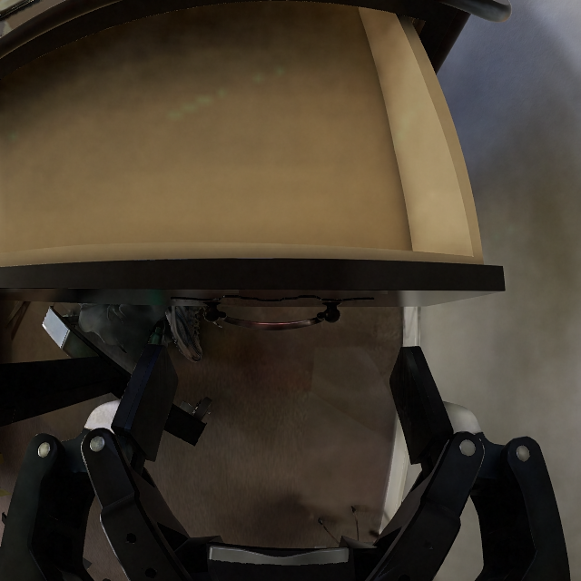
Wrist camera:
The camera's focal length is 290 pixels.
How far off are the gripper fingertips from the surface at [208, 16]?
a) 12.2 cm b) 35.5 cm c) 17.5 cm d) 24.9 cm
b) 35.5 cm
find the forward offset of the surface at [138, 15] from the fingertips along the approach axis
a) 3.4 cm b) 6.8 cm c) 13.5 cm d) 26.8 cm
c) 13.5 cm
If we only count the gripper's forward direction, how far is the surface at [293, 26] from the fingertips?
a) 9.8 cm b) 6.1 cm c) 25.0 cm d) 15.6 cm
c) 25.0 cm
Quick one: lateral offset from the jaws to the surface at [138, 15]?
a) 10.9 cm to the left b) 10.9 cm to the right
a) 10.9 cm to the left
